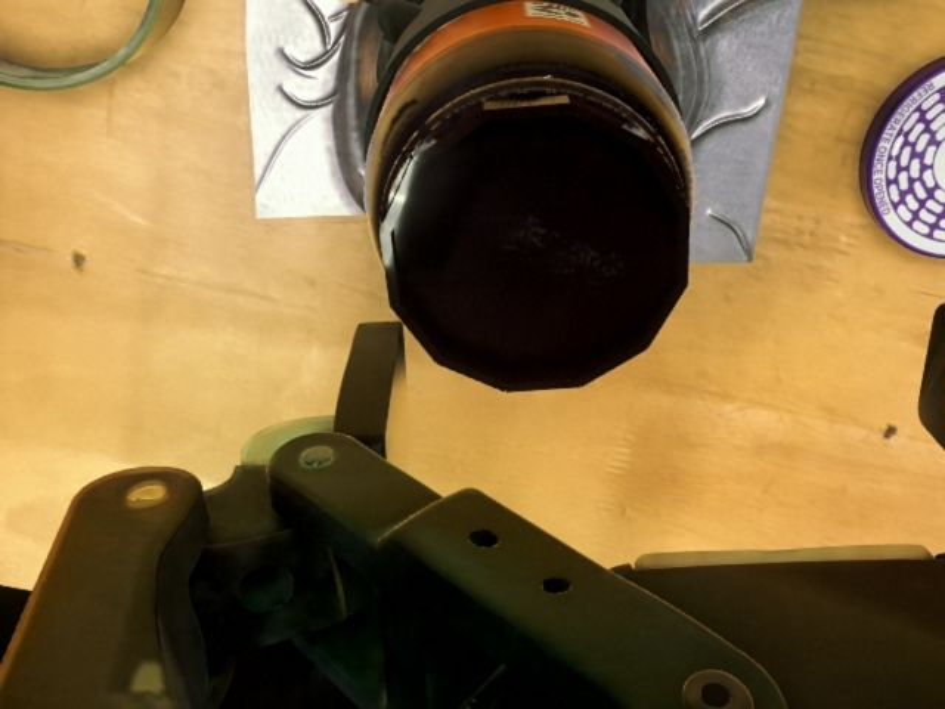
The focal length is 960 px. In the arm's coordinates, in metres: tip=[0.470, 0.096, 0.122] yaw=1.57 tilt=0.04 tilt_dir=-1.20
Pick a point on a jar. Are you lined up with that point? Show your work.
Jar: at (575, 167)
Going straight down, the gripper lands at: (629, 286)
Error right in the image ≈ -0.012 m
Error up in the image ≈ 0.025 m
Image right, in the arm's axes = (cos(yaw), sin(yaw)) = (cos(1.57), sin(1.57)) = (0.001, 1.000)
Image up, in the arm's axes = (-sin(yaw), cos(yaw)) = (-1.000, 0.001)
Move = error right × image right + error up × image up = -0.012 × (0.001, 1.000) + 0.025 × (-1.000, 0.001) = (-0.025, -0.012) m
New position = tip + move = (0.470, 0.096) + (-0.025, -0.012) = (0.445, 0.084) m
Distance to move = √((-0.025)² + (-0.012)²) = 0.028 m
Lined up (within 0.02 m)? 0.028 ≥ 0.02, so no
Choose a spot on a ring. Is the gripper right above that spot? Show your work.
Ring: at (170, 11)
Going straight down, the gripper lands at: (629, 286)
Error right in the image ≈ -0.119 m
Error up in the image ≈ 0.042 m
Image right, in the arm's axes = (cos(yaw), sin(yaw)) = (cos(1.57), sin(1.57)) = (0.001, 1.000)
Image up, in the arm's axes = (-sin(yaw), cos(yaw)) = (-1.000, 0.001)
Move = error right × image right + error up × image up = -0.119 × (0.001, 1.000) + 0.042 × (-1.000, 0.001) = (-0.042, -0.119) m
New position = tip + move = (0.470, 0.096) + (-0.042, -0.119) = (0.428, -0.023) m
Distance to move = √((-0.042)² + (-0.119)²) = 0.126 m
Lined up (within 0.02 m)? 0.126 ≥ 0.02, so no
